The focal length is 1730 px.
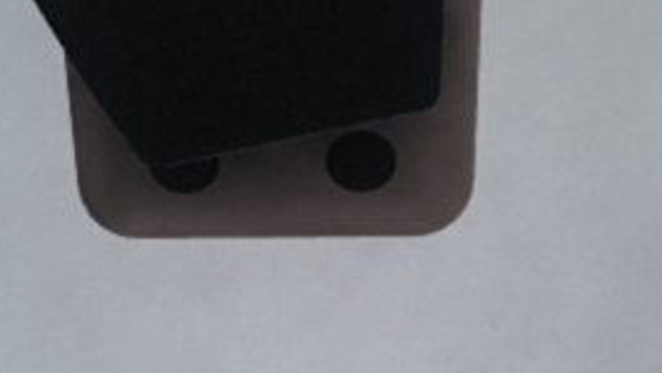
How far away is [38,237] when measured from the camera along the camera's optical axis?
0.28 metres

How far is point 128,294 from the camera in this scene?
277 millimetres

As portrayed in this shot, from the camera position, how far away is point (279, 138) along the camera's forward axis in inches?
4.58

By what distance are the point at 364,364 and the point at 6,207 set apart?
0.208 feet

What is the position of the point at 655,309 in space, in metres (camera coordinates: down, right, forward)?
(0.020, 0.053, 0.281)

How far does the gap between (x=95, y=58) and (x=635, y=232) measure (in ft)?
0.60

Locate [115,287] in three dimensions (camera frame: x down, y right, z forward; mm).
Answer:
(16, -35, 277)

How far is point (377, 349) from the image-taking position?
0.907 ft

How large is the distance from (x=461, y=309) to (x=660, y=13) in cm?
6.3

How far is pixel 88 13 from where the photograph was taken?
111 millimetres

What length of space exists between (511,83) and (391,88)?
0.584 feet

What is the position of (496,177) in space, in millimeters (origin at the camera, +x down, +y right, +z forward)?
(-1, 27, 285)

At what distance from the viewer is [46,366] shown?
0.895ft

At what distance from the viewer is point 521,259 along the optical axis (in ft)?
0.93

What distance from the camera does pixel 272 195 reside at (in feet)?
0.41

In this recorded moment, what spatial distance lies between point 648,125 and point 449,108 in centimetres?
17.3

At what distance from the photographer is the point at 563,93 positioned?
0.952 ft

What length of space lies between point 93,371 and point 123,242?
0.02 m
